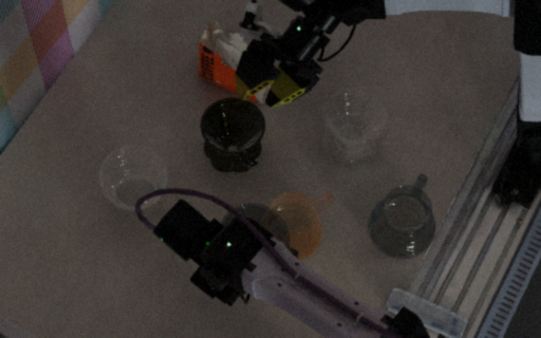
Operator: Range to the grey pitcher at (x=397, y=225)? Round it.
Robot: 1.8 meters
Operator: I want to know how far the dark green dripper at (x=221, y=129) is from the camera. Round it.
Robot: 1.8 meters
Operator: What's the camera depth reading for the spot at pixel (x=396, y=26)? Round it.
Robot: 2.0 meters
